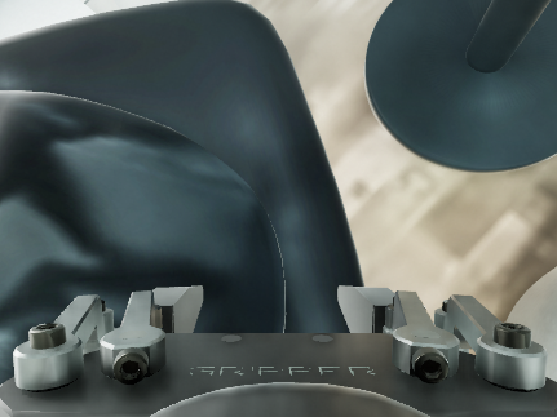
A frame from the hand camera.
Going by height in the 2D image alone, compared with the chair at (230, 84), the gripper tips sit lower.
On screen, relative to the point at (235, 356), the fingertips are higher.
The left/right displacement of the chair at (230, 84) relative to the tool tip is 3 cm to the left.
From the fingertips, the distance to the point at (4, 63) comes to 35 cm.
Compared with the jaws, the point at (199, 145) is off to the left.
